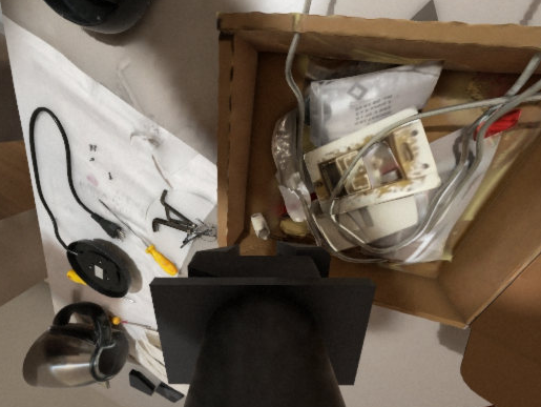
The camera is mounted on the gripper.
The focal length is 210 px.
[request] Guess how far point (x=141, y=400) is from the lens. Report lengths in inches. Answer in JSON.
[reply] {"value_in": 29.3}
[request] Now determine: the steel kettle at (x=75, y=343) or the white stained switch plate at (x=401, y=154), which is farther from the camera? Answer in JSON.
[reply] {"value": "steel kettle"}
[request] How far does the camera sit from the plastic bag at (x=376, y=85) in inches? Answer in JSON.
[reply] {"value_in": 7.3}
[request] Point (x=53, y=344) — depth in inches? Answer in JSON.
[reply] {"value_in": 17.5}
